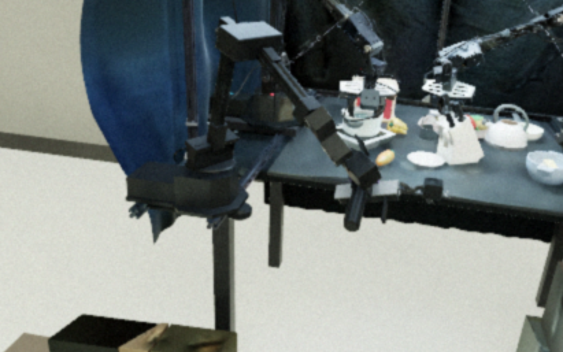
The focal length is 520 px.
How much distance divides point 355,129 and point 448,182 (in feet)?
0.998

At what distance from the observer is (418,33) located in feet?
5.858

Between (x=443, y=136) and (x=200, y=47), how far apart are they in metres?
0.654

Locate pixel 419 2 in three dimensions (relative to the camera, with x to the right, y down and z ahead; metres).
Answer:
(0.471, -0.594, 1.744)

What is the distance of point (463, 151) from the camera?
1349 millimetres

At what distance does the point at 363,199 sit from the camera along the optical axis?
32.82 inches

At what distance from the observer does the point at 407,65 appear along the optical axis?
183.7 centimetres

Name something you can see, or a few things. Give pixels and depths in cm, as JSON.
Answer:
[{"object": "white knife block", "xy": [466, 133], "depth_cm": 132.8}, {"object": "white toy kettle", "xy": [517, 137], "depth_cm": 146.4}, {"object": "blue bowl", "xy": [539, 170], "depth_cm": 125.0}]

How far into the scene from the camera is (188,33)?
1.206 metres

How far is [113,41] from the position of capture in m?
1.115

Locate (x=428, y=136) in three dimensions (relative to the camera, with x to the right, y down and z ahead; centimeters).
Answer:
(43.8, -11.9, 152.9)

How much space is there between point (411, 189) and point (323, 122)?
1.561ft

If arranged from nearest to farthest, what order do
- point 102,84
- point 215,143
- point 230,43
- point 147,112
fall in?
point 230,43
point 215,143
point 102,84
point 147,112

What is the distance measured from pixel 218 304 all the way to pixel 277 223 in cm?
61.3

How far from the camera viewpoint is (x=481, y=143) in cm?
153.5

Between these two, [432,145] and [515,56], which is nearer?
[432,145]

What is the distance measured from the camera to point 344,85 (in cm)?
138.4

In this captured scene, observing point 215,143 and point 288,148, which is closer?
point 215,143
